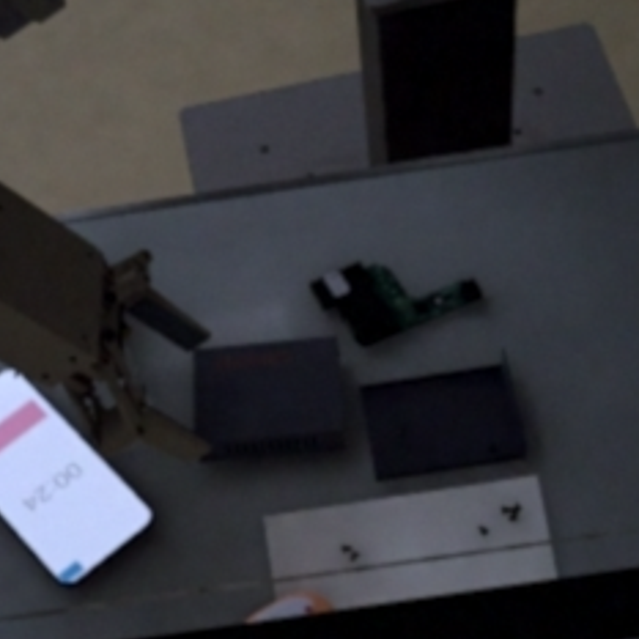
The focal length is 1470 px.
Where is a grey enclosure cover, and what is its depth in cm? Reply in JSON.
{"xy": [248, 415], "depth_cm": 93.5}
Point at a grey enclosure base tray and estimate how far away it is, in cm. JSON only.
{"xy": [396, 410], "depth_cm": 95.3}
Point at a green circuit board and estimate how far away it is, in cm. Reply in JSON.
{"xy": [377, 311], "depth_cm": 98.7}
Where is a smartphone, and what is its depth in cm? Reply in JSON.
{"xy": [58, 500], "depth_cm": 93.7}
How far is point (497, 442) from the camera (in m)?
0.932
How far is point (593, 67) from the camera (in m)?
1.682
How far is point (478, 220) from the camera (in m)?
1.031
